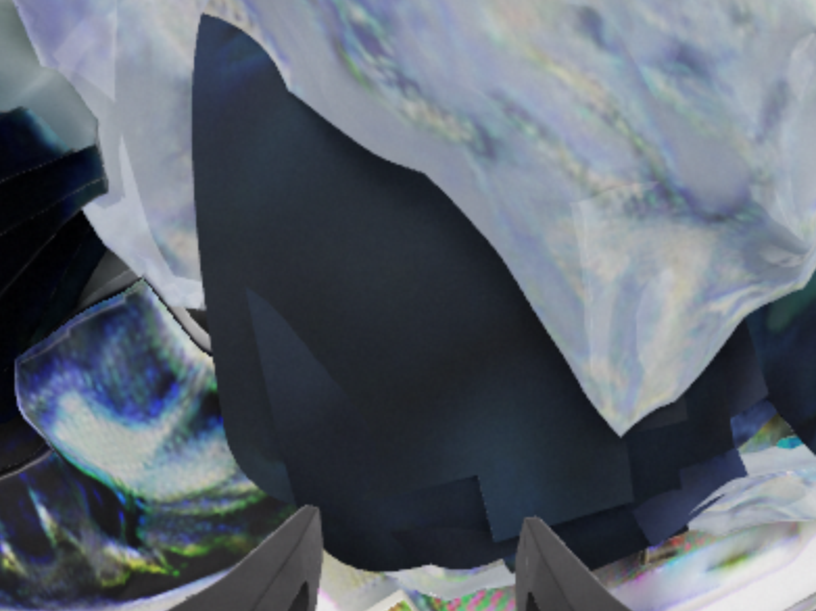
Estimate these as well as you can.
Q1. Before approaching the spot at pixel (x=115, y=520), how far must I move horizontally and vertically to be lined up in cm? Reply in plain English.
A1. The offset is 10.9cm left and 4.9cm down.

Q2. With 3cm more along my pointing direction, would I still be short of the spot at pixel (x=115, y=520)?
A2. yep

